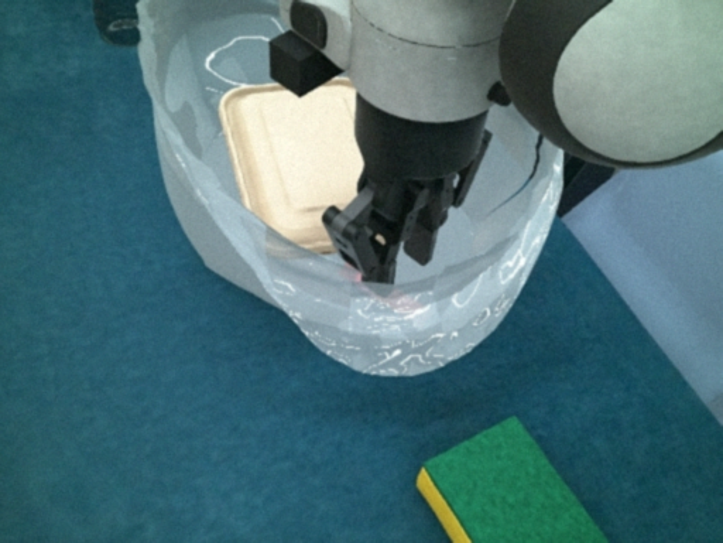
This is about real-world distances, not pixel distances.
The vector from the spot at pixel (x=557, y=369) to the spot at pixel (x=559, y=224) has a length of 14 cm.
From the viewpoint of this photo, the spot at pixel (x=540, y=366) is 57 cm away.
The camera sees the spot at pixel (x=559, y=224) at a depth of 66 cm.
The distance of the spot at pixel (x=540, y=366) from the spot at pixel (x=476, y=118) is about 21 cm.
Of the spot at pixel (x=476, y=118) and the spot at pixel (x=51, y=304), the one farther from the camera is the spot at pixel (x=51, y=304).
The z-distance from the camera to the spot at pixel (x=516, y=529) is 46 cm.
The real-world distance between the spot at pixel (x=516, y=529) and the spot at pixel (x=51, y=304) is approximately 34 cm.
